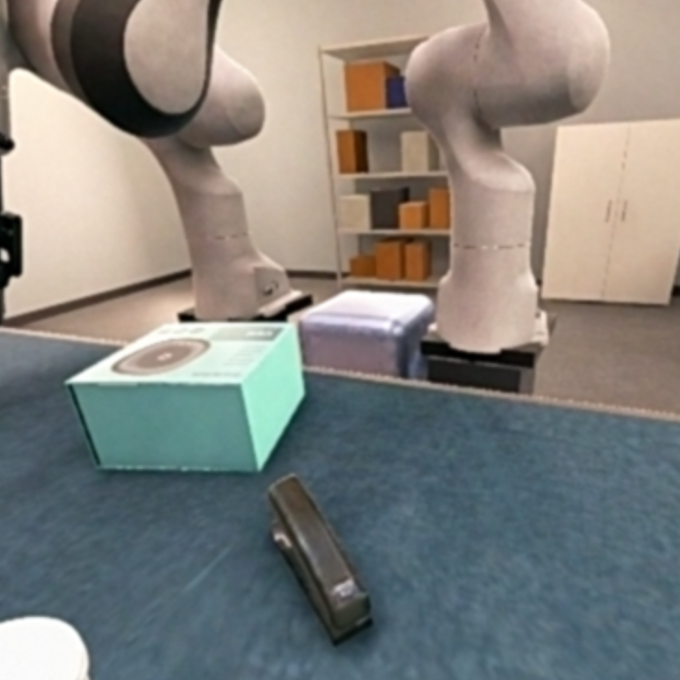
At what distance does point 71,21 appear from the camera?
1.167ft

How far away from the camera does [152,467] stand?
480 millimetres

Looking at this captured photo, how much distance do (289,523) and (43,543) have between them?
0.224 meters

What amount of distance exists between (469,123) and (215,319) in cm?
53.6

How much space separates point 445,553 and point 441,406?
0.239 m

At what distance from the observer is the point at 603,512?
34.1 centimetres

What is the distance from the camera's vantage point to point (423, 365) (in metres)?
0.861

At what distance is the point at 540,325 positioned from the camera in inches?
28.41

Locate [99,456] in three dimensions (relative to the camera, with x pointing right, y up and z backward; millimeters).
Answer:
(-229, -121, -490)

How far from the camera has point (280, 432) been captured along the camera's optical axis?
1.706 feet

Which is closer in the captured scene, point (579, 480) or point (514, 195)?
point (579, 480)

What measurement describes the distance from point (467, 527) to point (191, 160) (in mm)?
770

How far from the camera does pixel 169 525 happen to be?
1.292 feet

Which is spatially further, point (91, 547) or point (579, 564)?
point (91, 547)

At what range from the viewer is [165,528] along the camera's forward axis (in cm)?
39.0

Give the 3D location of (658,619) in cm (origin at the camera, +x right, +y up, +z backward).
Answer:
(19.7, -17.3, -24.5)

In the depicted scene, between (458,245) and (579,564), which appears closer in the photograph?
(579,564)
